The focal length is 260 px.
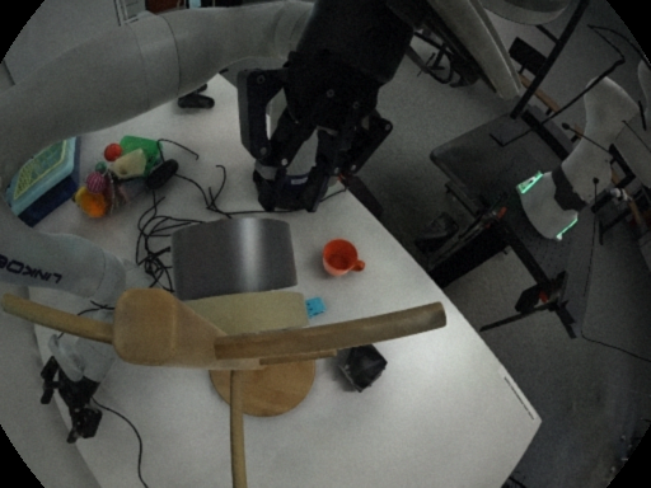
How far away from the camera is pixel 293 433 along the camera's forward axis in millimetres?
309

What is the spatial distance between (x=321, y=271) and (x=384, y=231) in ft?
0.513

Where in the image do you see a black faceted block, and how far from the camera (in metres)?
[365, 360], 0.338 metres

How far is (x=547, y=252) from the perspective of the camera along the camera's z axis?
0.446 meters

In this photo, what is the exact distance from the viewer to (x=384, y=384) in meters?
0.365

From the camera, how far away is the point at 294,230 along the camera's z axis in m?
0.470

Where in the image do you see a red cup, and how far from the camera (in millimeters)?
(337, 256), 458 millimeters

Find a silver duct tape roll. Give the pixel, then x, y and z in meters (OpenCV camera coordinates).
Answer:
(242, 268), at (-0.052, 0.016, 0.155)

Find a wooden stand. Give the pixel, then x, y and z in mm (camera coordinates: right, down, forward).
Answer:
[168, 339], at (-36, 22, 49)

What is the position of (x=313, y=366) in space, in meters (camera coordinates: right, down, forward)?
(-0.018, 0.182, 0.351)

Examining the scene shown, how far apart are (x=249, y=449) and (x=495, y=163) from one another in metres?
0.837

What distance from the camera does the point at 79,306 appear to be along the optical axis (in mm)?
319

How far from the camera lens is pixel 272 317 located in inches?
5.99

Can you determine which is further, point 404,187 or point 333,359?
point 404,187

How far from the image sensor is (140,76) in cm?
12.8

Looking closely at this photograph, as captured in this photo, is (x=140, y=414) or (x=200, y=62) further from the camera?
(x=140, y=414)

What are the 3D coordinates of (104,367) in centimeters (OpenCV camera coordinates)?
(-34.2, 19.2, 25.9)

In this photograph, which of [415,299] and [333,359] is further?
[415,299]

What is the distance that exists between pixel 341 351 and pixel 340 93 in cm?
35.5

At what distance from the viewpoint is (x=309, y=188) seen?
0.731 feet

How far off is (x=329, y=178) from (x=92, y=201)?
1.727ft
